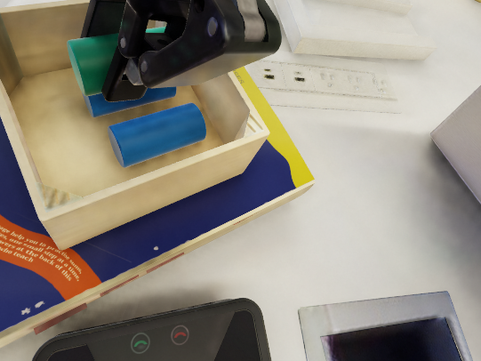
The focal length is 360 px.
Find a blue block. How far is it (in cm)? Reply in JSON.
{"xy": [166, 132], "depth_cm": 23.7}
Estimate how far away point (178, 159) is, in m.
0.261
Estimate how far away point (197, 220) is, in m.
0.247
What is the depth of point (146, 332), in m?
0.185
